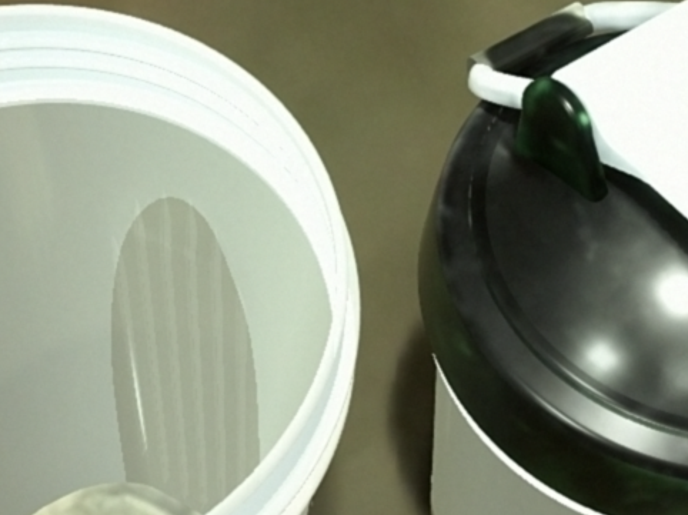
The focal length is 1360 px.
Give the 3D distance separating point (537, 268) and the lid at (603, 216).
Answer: Looks like 14 mm.
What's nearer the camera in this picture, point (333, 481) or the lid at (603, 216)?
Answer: Should be the lid at (603, 216).
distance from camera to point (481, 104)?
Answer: Depth: 249 mm.
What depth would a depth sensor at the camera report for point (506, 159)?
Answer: Roughly 236 mm from the viewpoint.
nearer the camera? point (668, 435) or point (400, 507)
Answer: Looks like point (668, 435).
